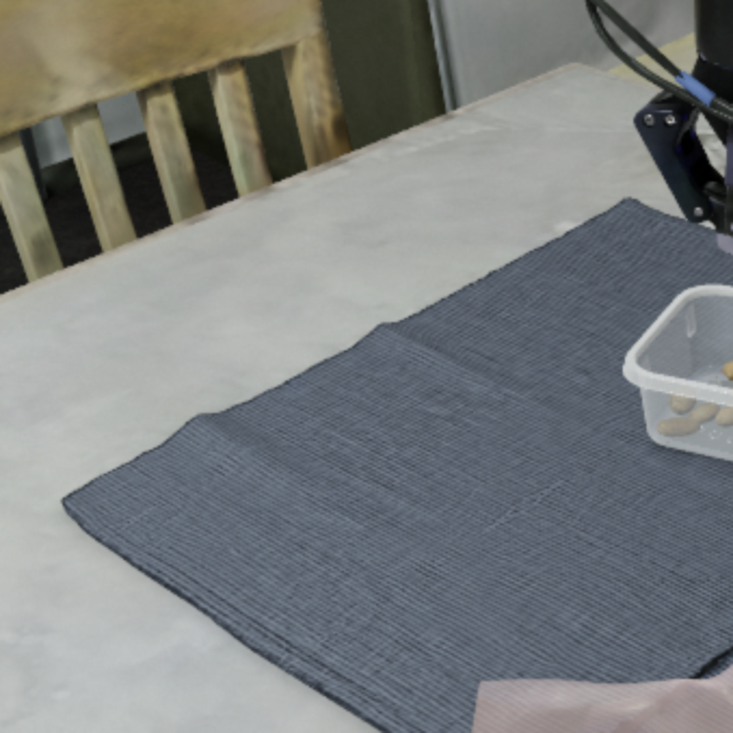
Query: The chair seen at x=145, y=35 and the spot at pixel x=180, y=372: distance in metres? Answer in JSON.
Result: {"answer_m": 0.376}
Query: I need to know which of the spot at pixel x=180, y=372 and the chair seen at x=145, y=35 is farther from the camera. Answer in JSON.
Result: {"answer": "chair seen at x=145, y=35"}
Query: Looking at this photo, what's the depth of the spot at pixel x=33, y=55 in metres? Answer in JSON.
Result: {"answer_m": 1.234}
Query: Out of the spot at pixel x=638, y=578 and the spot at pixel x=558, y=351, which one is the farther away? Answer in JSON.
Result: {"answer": "spot at pixel x=558, y=351"}
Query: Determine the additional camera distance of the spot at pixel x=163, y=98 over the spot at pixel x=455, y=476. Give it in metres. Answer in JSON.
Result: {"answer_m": 0.427}
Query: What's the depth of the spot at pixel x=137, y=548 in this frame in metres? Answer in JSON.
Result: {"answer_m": 0.848}
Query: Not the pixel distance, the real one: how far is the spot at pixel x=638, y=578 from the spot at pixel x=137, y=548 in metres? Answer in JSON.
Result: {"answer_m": 0.243}
